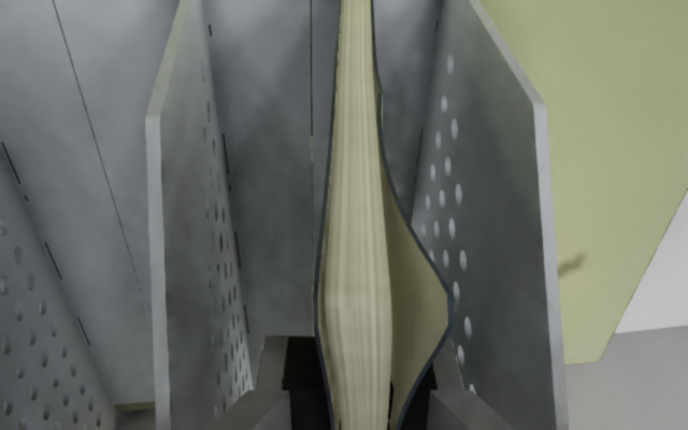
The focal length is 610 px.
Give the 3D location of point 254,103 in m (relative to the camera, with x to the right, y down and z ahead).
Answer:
(-0.034, -0.042, 0.229)

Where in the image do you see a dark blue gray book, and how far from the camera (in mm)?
(388, 332), 95 mm

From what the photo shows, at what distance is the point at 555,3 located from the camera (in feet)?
0.729

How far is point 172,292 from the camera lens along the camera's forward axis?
13.5 centimetres

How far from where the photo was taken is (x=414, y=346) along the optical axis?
0.336 feet

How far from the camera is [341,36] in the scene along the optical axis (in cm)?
15.4

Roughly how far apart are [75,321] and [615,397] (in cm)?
31.6

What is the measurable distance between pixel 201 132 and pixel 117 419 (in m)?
0.244

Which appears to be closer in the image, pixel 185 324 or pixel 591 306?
pixel 185 324

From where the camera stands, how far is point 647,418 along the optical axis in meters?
0.370

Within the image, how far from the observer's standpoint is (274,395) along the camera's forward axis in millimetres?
111

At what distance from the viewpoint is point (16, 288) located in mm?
236

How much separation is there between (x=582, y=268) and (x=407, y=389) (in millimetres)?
249

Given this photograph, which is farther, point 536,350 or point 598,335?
point 598,335

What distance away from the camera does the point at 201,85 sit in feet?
0.629

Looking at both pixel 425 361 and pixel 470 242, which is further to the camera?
pixel 470 242

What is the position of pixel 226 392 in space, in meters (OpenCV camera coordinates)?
(-0.042, 0.064, 0.219)

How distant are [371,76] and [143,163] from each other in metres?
0.131
